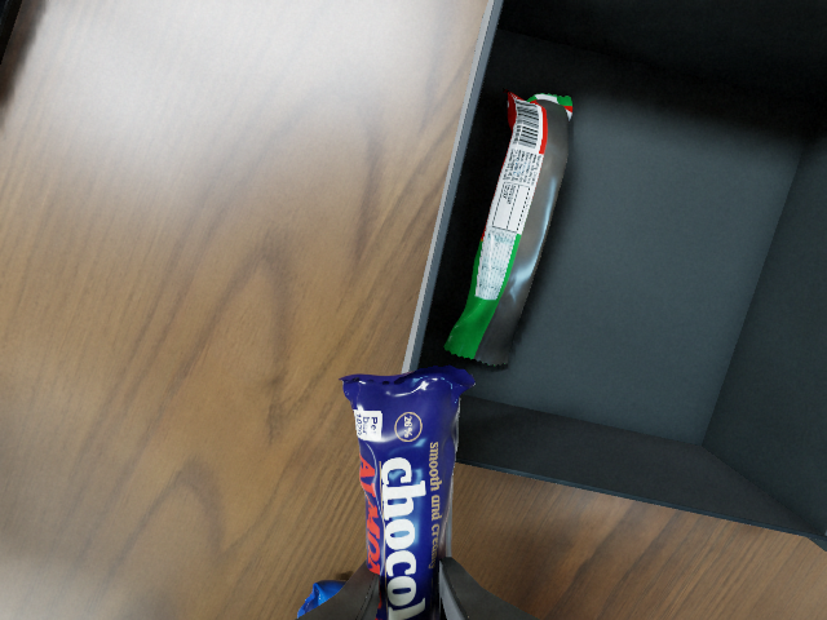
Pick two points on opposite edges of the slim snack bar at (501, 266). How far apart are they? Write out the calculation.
True size ~ 13.3 cm
Endpoints: (480, 361), (542, 93)
Size in the image = sqrt((542 - 480)**2 + (361 - 93)**2) = 275 px
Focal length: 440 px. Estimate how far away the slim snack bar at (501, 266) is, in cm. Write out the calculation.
Distance = focal length * true size / size in the image = 440 * 13.3 / 275 = 21.3 cm
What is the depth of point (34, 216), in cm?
23.6
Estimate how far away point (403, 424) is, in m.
0.12
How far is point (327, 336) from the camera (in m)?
0.24
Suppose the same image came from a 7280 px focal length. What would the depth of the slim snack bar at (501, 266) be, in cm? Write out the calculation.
Distance = focal length * true size / size in the image = 7280 * 13.3 / 275 = 352.1 cm
